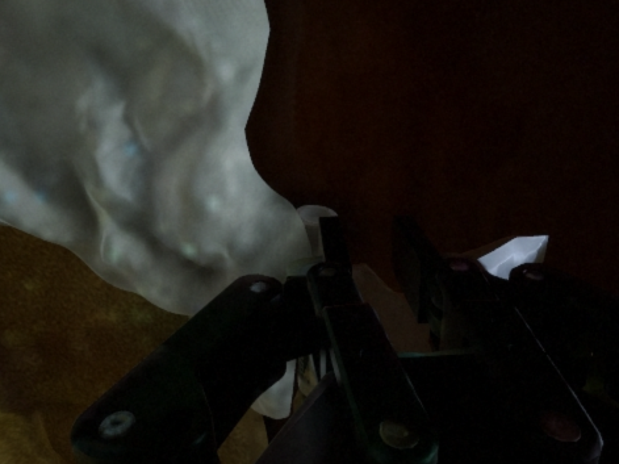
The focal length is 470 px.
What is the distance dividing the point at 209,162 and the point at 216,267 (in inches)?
1.79

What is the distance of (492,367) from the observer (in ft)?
0.288

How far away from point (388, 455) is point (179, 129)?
3.92 inches

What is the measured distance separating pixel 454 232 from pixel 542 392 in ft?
0.362

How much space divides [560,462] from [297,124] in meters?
0.132

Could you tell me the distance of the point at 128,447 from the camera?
0.077 m

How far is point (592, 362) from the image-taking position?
113 mm

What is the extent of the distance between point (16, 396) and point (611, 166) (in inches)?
11.84

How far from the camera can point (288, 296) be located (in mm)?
126

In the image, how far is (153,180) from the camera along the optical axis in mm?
137

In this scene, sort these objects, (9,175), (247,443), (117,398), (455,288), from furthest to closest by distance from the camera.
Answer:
(247,443) → (9,175) → (455,288) → (117,398)

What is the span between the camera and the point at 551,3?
14.1cm

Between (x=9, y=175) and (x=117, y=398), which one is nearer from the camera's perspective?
(x=117, y=398)

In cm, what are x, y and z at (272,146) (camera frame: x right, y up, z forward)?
(-1.4, 3.3, 17.8)

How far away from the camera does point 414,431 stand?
0.074m

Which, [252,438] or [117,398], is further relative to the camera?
[252,438]

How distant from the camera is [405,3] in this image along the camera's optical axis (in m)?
0.147

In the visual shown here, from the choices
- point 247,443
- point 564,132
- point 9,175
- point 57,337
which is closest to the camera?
point 9,175

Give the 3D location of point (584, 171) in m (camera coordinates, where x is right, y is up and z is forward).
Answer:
(0.099, 0.022, 0.167)

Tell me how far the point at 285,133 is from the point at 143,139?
0.190 feet

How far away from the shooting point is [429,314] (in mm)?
138

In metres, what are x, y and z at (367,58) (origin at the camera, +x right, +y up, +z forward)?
(0.020, 0.060, 0.157)

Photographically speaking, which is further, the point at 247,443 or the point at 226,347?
the point at 247,443
